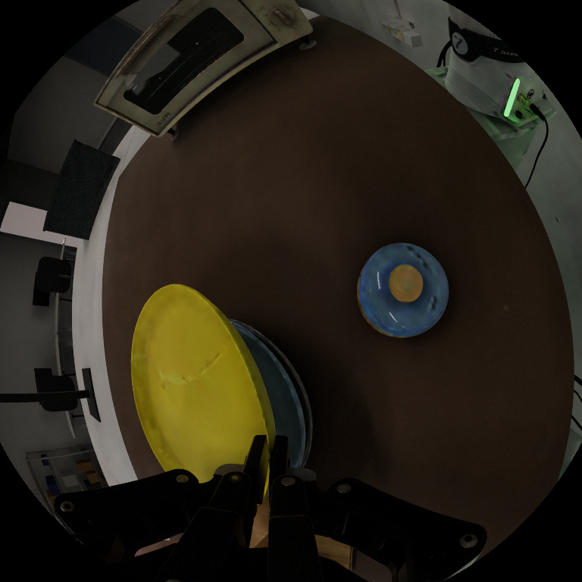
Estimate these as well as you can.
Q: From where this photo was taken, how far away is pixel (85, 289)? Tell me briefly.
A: About 62.9 centimeters.
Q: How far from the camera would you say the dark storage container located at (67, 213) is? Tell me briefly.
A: I'd estimate 55.7 centimeters.
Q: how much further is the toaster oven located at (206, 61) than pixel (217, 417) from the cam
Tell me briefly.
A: By about 7.9 centimeters.
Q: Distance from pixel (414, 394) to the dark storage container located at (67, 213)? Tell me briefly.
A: 115.7 centimeters
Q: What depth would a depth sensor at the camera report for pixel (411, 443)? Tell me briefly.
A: Somewhere near 12.8 centimeters.
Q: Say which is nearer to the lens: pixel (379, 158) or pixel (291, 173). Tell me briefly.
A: Should be pixel (379, 158).
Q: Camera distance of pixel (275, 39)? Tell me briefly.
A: Maybe 19.4 centimeters.
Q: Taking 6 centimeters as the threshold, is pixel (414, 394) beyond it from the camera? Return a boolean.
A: True
